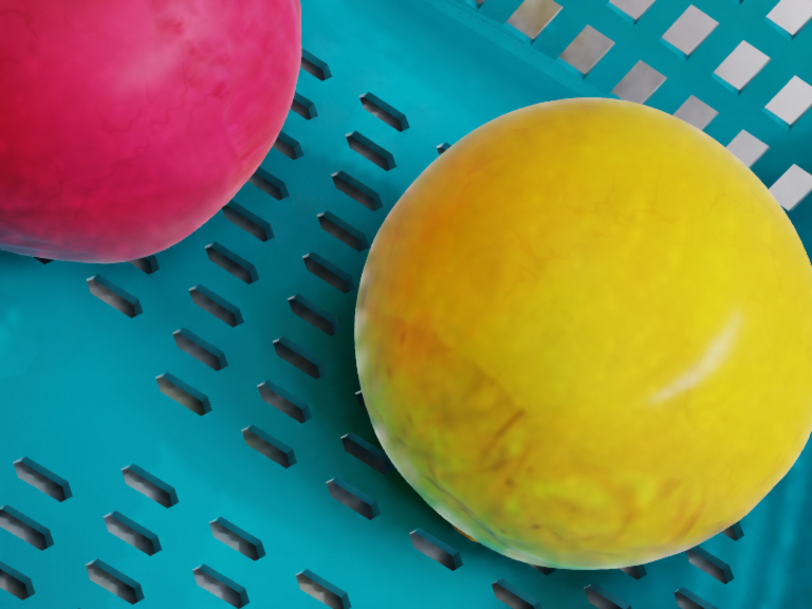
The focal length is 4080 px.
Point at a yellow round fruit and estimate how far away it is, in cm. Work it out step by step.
Location: (597, 272)
Edges: (423, 171), (756, 504)
Apparent size = sqrt((756 - 423)^2 + (504 - 171)^2) = 471 px
Physical size: about 6.8 cm
Depth = focal length * physical size / apparent size = 4080 * 6.8 / 471 = 58.9 cm
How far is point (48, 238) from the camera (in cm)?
56.1
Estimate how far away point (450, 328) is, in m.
0.57
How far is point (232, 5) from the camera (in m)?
0.55
